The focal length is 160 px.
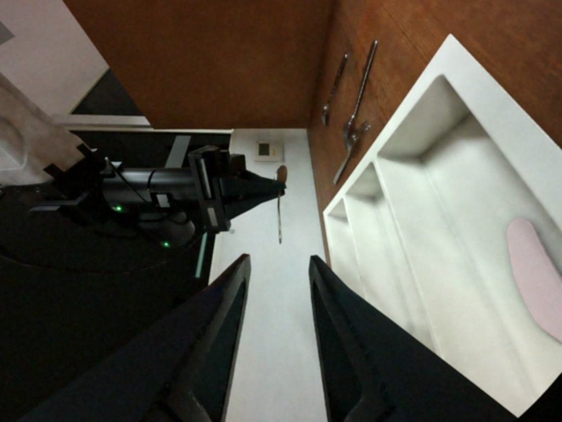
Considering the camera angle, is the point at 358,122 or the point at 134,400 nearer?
the point at 134,400

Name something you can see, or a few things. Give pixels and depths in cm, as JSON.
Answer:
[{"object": "pale pink plastic knife", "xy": [545, 298], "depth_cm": 10.7}, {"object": "silver fork", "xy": [353, 140], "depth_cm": 33.9}]

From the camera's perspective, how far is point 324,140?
571 millimetres

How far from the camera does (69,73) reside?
1101 millimetres

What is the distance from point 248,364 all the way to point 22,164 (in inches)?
21.75

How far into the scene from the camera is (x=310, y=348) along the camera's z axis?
1.504 feet

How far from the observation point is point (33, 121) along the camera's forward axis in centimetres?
15.1

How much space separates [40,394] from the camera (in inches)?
16.94

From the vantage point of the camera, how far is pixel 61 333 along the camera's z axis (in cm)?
48.7

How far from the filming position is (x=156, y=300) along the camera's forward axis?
53.7 cm

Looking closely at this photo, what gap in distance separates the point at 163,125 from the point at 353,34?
2.806ft

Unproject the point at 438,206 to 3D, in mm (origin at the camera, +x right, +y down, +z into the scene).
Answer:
(169, -5, 177)

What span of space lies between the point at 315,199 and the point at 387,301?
480 millimetres

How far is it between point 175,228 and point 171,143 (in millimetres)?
820

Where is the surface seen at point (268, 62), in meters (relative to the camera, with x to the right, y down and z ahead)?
(-0.048, -0.554, 0.618)

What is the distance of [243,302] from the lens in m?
0.085

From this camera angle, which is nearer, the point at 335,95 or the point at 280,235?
the point at 280,235

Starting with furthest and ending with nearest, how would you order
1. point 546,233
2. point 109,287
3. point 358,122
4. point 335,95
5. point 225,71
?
point 225,71 > point 109,287 > point 335,95 > point 358,122 > point 546,233
